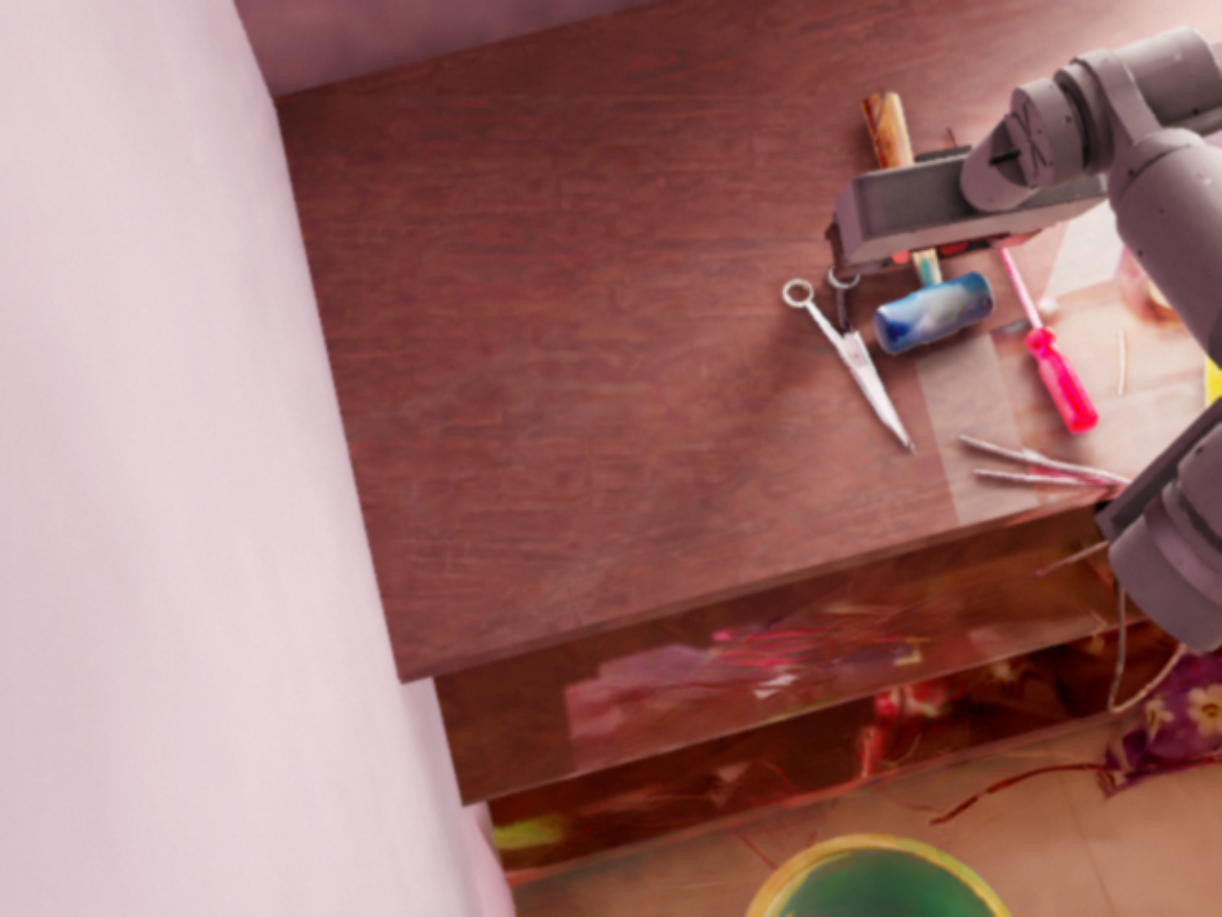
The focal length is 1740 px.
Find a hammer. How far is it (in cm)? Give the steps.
Location: (969, 293)
Opposite edges: (874, 315), (979, 274)
Apparent size = sqrt((979 - 874)^2 + (315 - 274)^2) = 113 px
Real size: about 9.2 cm
Distance = focal length * real size / apparent size = 1740 * 9.2 / 113 = 141.7 cm
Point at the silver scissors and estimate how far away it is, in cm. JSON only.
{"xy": [869, 379], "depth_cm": 141.8}
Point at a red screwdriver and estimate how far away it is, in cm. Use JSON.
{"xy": [1085, 413], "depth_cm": 136.1}
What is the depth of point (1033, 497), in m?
1.37
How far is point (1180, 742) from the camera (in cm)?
199.3
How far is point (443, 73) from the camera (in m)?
1.59
